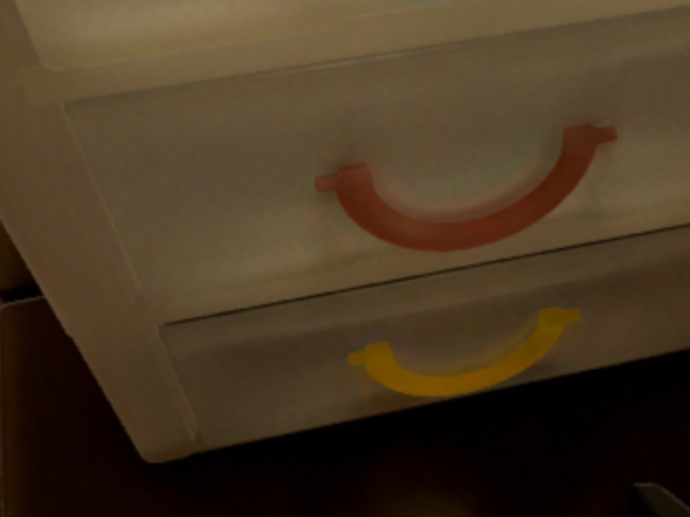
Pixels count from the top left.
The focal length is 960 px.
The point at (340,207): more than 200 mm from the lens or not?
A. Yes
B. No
B

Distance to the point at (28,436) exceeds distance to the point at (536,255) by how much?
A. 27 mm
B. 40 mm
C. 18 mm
B

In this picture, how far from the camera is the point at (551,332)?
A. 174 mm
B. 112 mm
A

